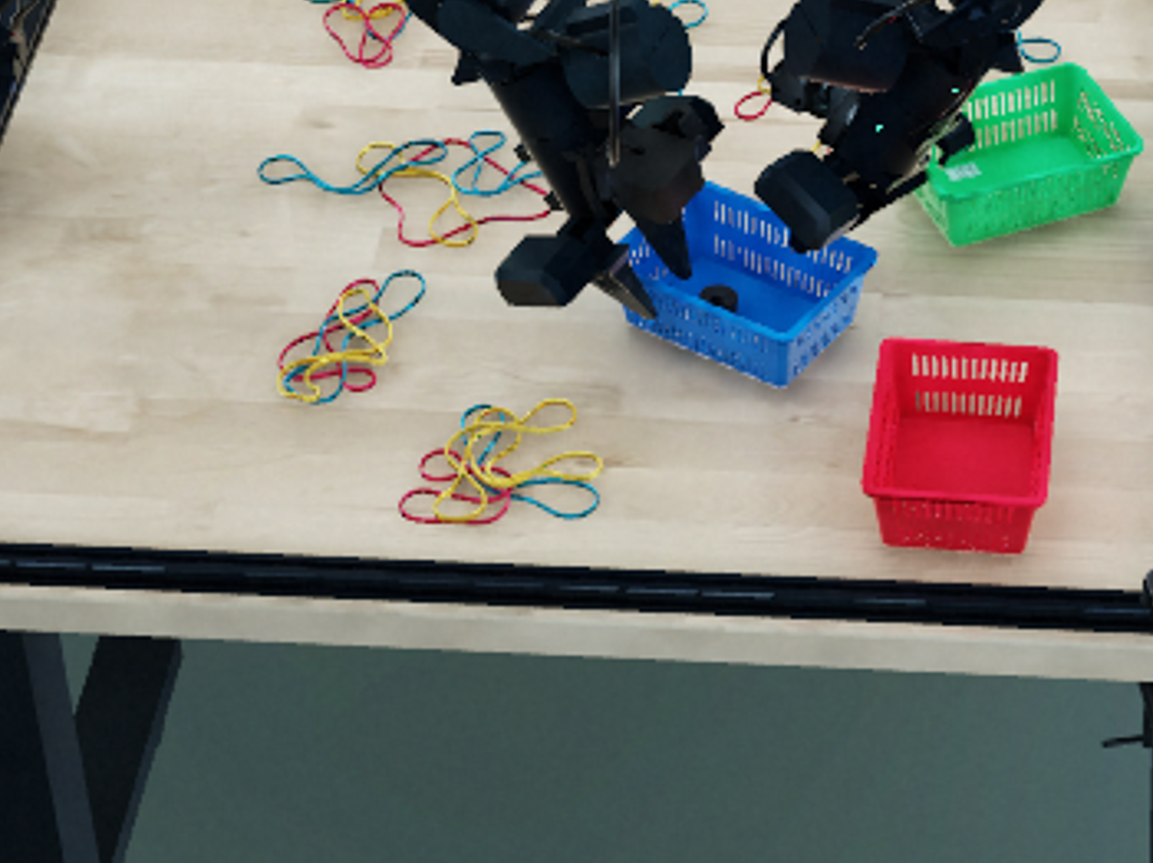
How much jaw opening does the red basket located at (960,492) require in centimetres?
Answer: 12
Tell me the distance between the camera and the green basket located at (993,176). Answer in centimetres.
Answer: 270
